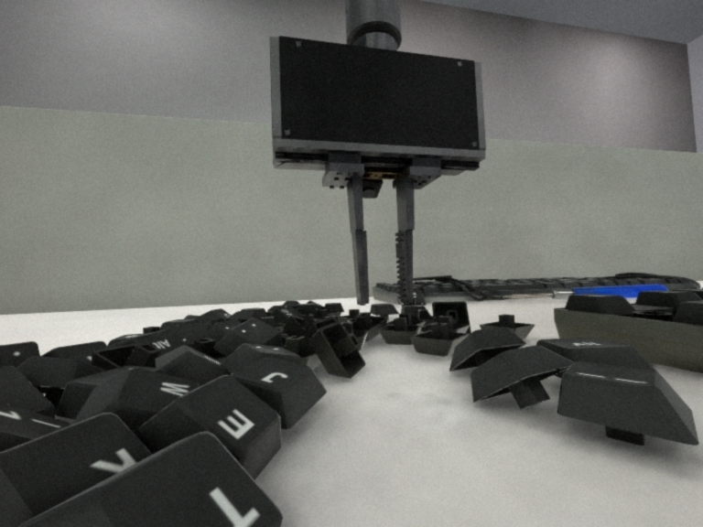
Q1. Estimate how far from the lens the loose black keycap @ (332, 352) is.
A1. 10.1 cm.

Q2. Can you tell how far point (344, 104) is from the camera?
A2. 22.3 cm.

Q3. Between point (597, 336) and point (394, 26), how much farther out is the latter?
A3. 11.6 cm.

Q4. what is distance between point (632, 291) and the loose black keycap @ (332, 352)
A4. 39.2 cm.

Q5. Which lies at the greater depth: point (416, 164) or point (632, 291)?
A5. Point (632, 291).

